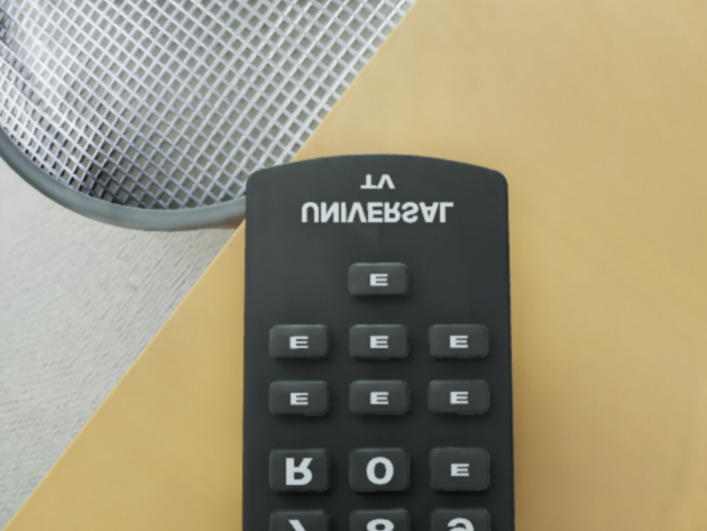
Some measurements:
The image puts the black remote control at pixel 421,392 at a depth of 0.138m.
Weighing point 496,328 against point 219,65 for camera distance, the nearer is point 496,328.
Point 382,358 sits 0.138m from the camera.
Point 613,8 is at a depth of 0.186m.
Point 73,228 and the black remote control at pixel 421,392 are 0.909m apart.
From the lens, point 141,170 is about 0.496m away.
